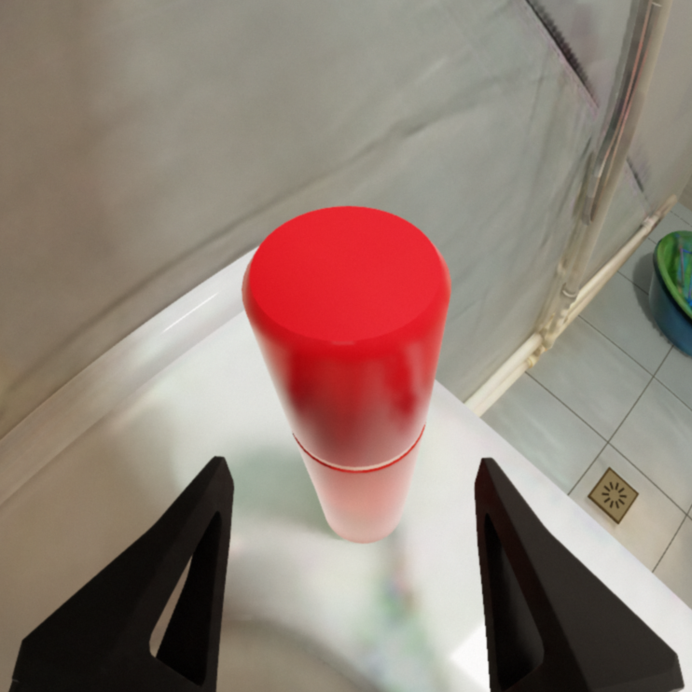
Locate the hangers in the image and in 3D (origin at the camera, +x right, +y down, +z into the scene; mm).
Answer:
[690,300], at (1015, -156, 1147)

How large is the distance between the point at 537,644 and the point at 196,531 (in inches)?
3.58

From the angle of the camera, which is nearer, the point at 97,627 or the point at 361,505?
the point at 97,627

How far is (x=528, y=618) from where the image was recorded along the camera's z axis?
0.333 feet

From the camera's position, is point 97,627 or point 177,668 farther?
point 177,668

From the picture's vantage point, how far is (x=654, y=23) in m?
0.313

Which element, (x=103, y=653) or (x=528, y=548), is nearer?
(x=103, y=653)

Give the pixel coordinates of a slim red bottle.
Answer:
(369, 500)

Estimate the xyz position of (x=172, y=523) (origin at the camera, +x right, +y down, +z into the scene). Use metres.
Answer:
(-0.039, 0.039, 0.096)

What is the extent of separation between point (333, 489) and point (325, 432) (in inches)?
1.55

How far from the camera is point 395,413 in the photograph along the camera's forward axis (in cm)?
8.7

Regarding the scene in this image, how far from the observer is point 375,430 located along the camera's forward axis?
0.090m

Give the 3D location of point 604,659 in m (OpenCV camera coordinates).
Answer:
(0.041, 0.049, 0.056)

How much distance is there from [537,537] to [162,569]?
78mm

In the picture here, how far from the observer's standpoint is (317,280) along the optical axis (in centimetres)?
7.6

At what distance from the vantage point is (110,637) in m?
0.063

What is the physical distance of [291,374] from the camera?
0.254 feet

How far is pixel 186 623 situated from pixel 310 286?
0.309 ft

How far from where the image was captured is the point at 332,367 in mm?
71
